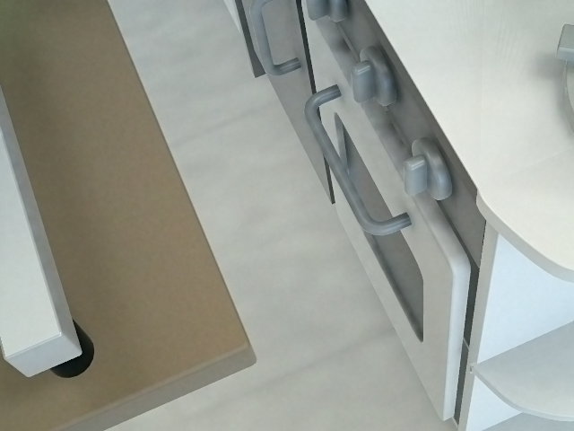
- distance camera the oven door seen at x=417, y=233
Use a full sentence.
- The oven door seen at x=417, y=233 lies at roughly 60.8 centimetres from the camera.
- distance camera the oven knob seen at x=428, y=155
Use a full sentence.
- The oven knob seen at x=428, y=155 lies at roughly 52.0 centimetres from the camera.
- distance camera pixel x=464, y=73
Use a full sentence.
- Pixel x=464, y=73 lies at roughly 49.7 centimetres from the camera.
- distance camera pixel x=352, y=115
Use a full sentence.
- Pixel x=352, y=115 lies at roughly 65.6 centimetres from the camera.
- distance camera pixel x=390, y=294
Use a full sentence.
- Pixel x=390, y=294 lies at roughly 83.0 centimetres from the camera.
